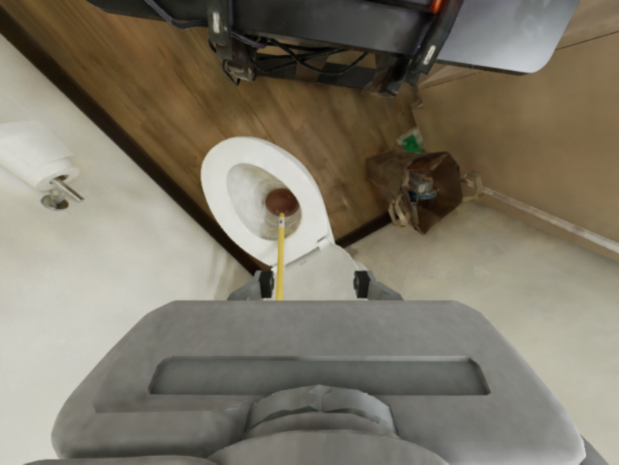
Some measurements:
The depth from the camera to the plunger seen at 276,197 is 79.7 cm.
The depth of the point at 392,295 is 14.0 cm.
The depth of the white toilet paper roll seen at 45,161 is 49.7 cm.
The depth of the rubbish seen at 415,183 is 77.7 cm.
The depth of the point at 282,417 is 6.3 cm.
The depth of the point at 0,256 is 43.4 cm.
